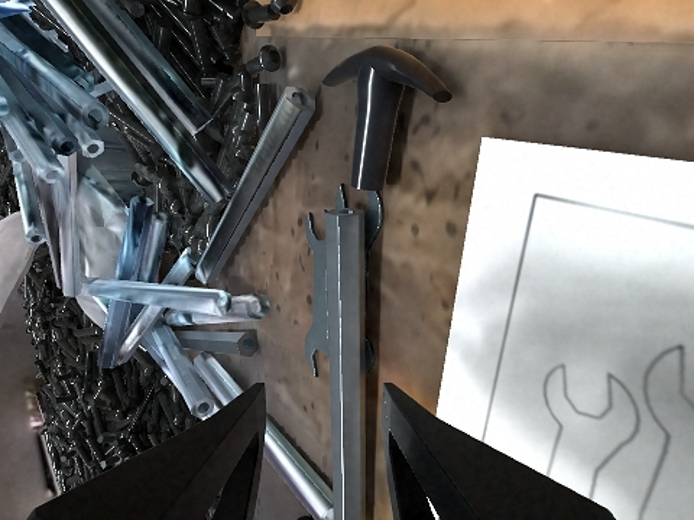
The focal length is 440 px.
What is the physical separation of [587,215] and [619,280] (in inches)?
0.81

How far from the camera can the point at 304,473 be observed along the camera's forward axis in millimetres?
282

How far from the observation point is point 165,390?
47.6 cm

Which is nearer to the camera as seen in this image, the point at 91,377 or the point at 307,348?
the point at 307,348

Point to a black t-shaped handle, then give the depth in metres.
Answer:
(389, 75), 0.160 metres

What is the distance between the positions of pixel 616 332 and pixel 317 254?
0.473 ft

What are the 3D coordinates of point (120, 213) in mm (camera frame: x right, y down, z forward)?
(-221, -46, 417)

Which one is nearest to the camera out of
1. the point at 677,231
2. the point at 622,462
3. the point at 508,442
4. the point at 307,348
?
the point at 677,231

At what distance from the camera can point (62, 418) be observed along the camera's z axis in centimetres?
58.0

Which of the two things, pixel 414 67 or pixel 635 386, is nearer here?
pixel 635 386

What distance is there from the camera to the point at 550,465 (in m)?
0.158

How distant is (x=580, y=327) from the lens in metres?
0.141

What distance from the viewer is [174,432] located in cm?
44.0

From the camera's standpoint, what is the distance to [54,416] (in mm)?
609

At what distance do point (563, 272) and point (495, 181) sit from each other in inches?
1.45

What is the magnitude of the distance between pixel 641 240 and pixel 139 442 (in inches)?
20.42

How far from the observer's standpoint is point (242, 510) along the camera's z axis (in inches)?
4.21

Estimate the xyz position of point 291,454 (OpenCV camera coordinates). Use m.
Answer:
(-0.038, 0.129, 0.295)
